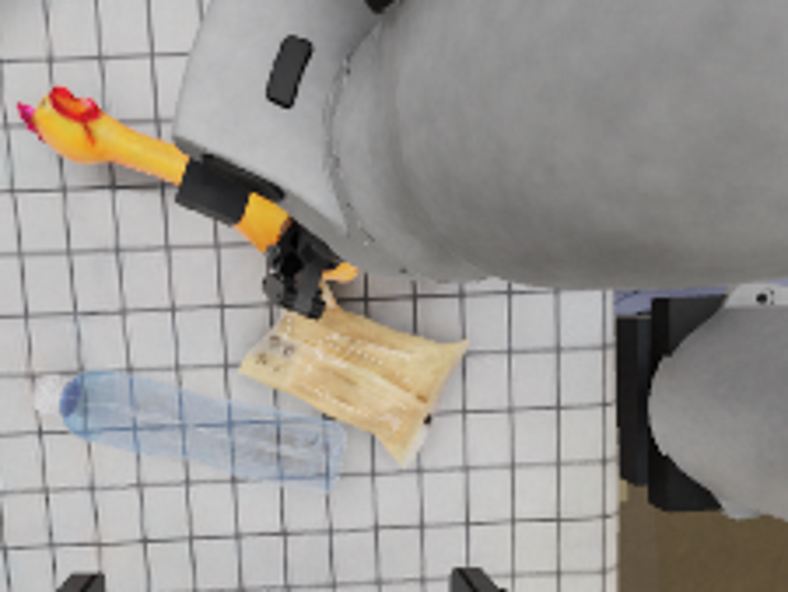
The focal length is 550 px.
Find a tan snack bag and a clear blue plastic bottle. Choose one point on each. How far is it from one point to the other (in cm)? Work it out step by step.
Tan snack bag: at (386, 373), depth ≈ 41.2 cm
Clear blue plastic bottle: at (288, 436), depth ≈ 39.5 cm
Offset in the image plane ≈ 8.6 cm
Depth offset = 41.2 − 39.5 = 1.7 cm
Distance = √(offset in the image plane² + depth offset²) = √(8.6² + 1.7²) = 8.8 cm
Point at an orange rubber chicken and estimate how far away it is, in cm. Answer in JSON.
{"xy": [110, 138], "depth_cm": 37.1}
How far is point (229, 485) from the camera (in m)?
0.45
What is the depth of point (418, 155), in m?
0.12
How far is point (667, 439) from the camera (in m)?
0.43
